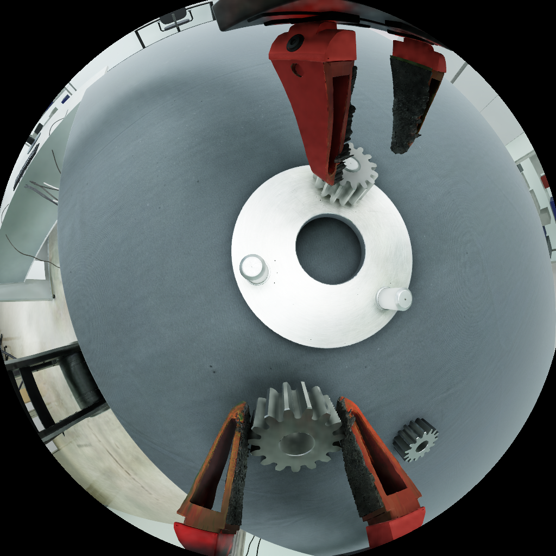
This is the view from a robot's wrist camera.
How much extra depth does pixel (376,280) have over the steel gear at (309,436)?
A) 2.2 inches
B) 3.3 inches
A)

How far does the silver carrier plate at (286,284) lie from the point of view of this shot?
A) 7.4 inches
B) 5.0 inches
B)

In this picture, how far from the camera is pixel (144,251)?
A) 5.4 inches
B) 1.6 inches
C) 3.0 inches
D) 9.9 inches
A)

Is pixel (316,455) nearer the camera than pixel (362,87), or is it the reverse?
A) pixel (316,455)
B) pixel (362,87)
A)

